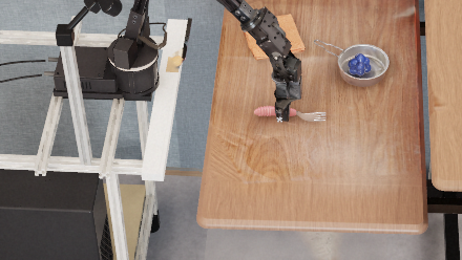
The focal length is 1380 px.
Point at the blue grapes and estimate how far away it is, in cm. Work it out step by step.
Position in the image: (361, 64)
Edge pixels: (356, 54), (362, 75)
Size in pixels = sqrt((362 - 356)**2 + (75 - 54)**2) = 22 px
Physical size ~ 4.2 cm
Depth = focal length * physical size / size in pixels = 1380 * 4.2 / 22 = 263.5 cm
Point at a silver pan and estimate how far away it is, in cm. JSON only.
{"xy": [373, 55], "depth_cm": 272.6}
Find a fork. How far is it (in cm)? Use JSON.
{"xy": [313, 117], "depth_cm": 260.2}
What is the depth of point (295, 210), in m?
2.455
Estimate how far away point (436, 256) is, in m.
3.162
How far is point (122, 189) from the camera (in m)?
3.129
